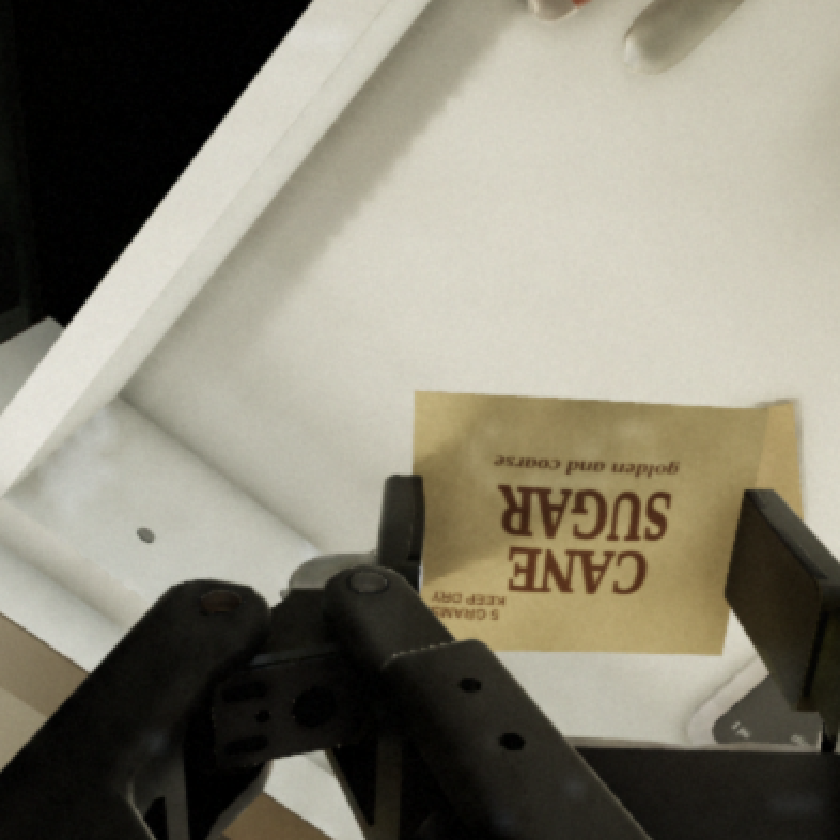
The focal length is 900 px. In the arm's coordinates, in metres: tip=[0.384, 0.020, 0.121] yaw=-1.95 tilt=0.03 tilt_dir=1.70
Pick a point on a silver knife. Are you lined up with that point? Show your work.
Silver knife: pixel (661, 52)
Where the gripper would land: (521, 322)
Offset right in the picture ≈ 0.036 m
Offset up in the picture ≈ 0.089 m
Picture right, in the arm's axes = (cos(yaw), sin(yaw)) = (cos(-1.95), sin(-1.95)) = (-0.370, -0.929)
Picture up, in the arm's axes = (-sin(yaw), cos(yaw)) = (0.929, -0.370)
Move = offset right × picture right + offset up × picture up = 0.036 × (-0.370, -0.929) + 0.089 × (0.929, -0.370) = (0.069, -0.066) m
Goal = tip + move = (0.384, 0.020) + (0.069, -0.066) = (0.453, -0.046) m
Distance to move = √(0.069² + (-0.066)²) = 0.095 m
Lined up (within 0.02 m)? 0.095 ≥ 0.02, so no
